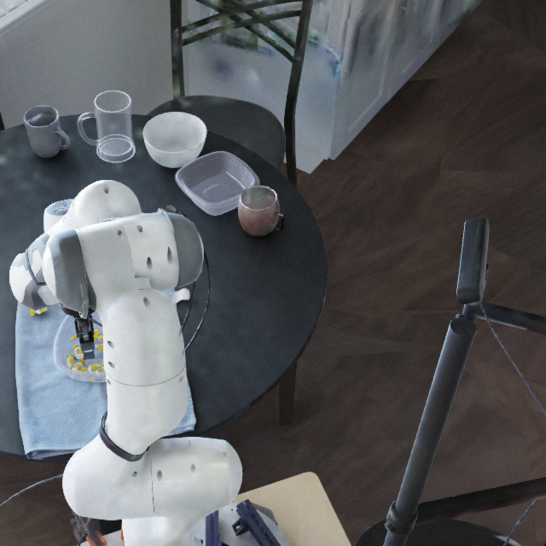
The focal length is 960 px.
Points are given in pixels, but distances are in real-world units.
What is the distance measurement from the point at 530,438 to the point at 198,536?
54.38 inches

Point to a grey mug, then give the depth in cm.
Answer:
(47, 125), 233.8 cm

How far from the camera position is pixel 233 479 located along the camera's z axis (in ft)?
4.501

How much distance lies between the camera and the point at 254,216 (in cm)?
219.5

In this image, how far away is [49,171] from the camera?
7.838ft

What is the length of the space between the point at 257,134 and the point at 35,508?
4.158 feet

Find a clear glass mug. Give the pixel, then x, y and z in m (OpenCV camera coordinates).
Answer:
(110, 136), at (-0.399, -0.336, 2.367)

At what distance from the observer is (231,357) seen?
2.015 metres

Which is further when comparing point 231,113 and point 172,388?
point 231,113

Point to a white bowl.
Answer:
[171, 141]

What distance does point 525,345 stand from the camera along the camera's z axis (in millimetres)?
3038

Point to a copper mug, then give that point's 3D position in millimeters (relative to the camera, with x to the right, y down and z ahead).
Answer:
(252,210), at (-45, -142, 2184)

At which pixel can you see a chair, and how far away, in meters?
(272, 145), 2.936 meters

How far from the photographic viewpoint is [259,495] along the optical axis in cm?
181.1

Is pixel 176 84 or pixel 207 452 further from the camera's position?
pixel 176 84

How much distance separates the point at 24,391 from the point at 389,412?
4.119 ft

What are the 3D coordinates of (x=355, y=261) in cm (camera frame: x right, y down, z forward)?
(27.7, -3.9, 325.0)

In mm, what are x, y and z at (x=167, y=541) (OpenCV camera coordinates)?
(-156, 398, 1433)

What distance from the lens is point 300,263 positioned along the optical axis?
87.05 inches

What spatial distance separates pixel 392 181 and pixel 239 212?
1.426 m

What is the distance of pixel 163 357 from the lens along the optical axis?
1.259 m

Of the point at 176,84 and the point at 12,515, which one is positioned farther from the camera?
the point at 176,84

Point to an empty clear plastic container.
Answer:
(212,179)
